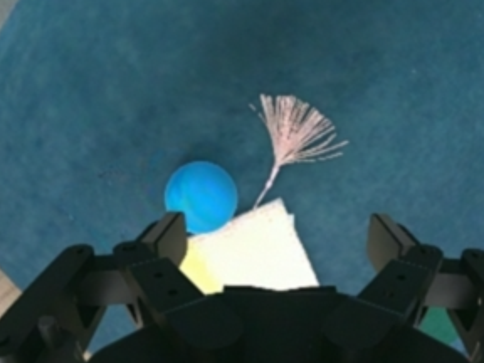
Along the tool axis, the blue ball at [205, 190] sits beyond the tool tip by 9.5 centimetres.
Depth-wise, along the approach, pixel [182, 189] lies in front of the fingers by 9.5 centimetres.
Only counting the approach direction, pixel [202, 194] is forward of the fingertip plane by 9.3 centimetres.
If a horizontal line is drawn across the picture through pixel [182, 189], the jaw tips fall below it.
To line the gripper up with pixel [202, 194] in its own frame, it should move 5.8 centimetres left and 1.2 centimetres down.
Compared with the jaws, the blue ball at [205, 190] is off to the left.
